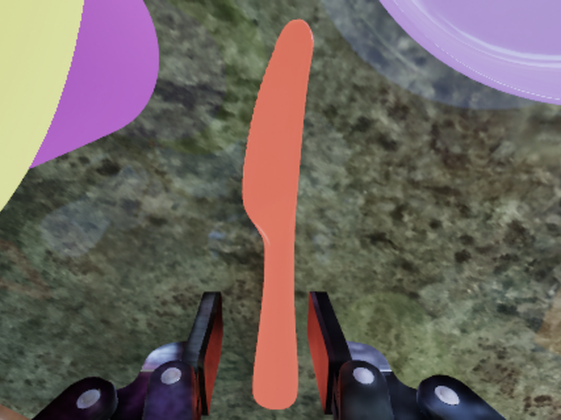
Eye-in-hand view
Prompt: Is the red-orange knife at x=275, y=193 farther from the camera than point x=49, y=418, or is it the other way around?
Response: The red-orange knife at x=275, y=193

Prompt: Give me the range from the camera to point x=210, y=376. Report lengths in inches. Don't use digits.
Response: Four inches

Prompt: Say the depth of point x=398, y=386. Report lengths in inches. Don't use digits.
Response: Three inches

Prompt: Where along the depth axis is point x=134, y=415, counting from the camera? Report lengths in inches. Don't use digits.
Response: Three inches

